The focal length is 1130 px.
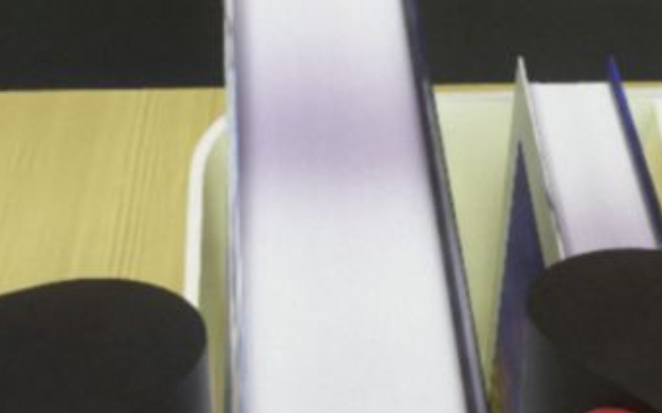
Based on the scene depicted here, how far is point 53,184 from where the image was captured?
68.6 cm

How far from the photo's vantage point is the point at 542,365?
0.352ft

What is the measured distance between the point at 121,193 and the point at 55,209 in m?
0.039

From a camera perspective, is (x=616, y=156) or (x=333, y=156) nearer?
(x=333, y=156)

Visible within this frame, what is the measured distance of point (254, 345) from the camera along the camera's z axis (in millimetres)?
135

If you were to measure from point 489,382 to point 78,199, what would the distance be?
30.6 centimetres

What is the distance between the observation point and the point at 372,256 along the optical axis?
14.7 cm

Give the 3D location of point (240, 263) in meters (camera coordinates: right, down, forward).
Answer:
(-0.011, 0.007, 0.140)

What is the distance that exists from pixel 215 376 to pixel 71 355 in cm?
31.8

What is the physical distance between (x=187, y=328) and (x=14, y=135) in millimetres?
642

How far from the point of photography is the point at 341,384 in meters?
0.133

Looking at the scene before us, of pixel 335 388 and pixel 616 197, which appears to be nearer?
pixel 335 388

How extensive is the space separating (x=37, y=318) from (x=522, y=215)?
0.915 ft

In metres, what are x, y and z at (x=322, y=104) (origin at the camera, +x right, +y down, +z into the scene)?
(-0.001, -0.015, 0.166)

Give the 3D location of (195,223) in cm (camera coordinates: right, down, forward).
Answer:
(-4.8, 0.6, 40.2)

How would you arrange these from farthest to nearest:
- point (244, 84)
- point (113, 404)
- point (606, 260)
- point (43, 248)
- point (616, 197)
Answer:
1. point (43, 248)
2. point (616, 197)
3. point (244, 84)
4. point (606, 260)
5. point (113, 404)

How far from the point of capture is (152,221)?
2.169 feet

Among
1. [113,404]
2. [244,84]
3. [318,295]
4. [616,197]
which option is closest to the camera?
[113,404]

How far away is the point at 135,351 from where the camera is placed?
10.5 centimetres

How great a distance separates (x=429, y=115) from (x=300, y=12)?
3.3 cm

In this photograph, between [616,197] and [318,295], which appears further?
[616,197]

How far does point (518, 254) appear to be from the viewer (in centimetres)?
38.5

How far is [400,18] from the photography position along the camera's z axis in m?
0.182
